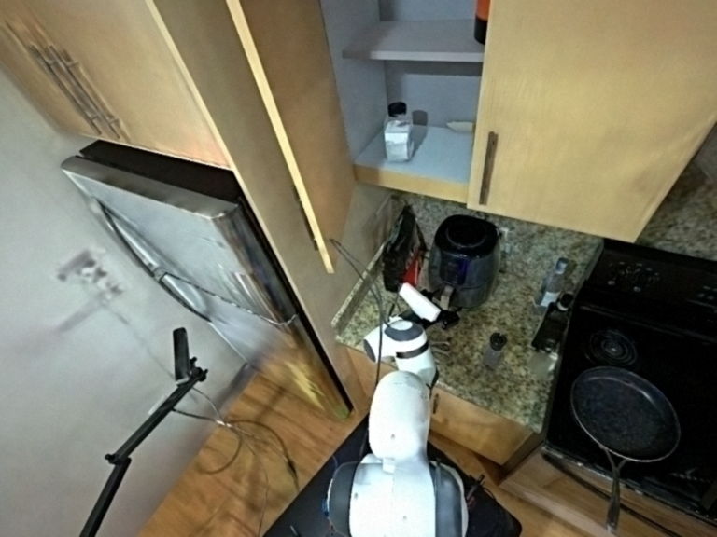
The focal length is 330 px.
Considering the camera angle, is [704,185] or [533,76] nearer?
[533,76]

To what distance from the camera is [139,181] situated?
918 mm

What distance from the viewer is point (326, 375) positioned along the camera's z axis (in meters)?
1.537

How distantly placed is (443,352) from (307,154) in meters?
0.951

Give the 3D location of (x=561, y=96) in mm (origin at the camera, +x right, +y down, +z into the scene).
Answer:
(403, -342, 660)

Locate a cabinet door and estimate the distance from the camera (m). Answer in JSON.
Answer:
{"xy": [288, 34], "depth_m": 0.601}

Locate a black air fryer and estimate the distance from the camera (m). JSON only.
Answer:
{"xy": [466, 246], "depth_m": 1.222}

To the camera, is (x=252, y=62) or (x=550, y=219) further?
(x=550, y=219)

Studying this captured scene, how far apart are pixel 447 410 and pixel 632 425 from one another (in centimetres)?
68.1

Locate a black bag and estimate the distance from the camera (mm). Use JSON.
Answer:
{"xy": [394, 267], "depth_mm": 1455}

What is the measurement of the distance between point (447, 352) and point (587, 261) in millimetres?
631

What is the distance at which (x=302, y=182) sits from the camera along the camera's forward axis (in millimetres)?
671

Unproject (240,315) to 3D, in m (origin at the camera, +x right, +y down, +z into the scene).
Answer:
(-0.462, 0.184, 1.302)

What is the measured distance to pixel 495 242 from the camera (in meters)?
1.221

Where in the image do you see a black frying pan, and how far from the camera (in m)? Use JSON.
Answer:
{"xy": [597, 393], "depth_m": 1.085}

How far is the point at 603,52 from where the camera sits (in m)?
0.582

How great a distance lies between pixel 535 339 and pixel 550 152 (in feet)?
2.472

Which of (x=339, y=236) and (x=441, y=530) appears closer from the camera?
(x=441, y=530)

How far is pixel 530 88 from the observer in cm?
67.5

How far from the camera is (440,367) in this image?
1.284 meters

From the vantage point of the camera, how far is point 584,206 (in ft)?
2.627

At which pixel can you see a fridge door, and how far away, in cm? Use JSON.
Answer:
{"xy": [283, 353], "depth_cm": 143.2}
